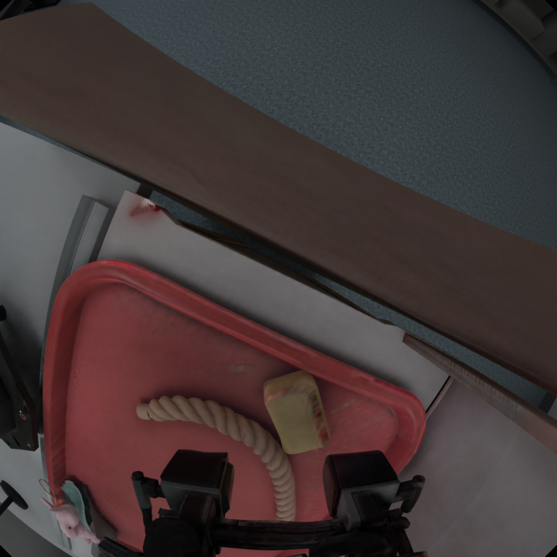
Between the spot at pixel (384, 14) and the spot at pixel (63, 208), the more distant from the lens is the spot at pixel (384, 14).
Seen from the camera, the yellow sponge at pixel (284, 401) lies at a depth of fourteen centimetres.
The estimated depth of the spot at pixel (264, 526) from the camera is seven centimetres.
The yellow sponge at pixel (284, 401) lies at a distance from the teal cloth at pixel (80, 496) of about twenty-eight centimetres.
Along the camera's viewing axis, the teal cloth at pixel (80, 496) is sixteen centimetres out.
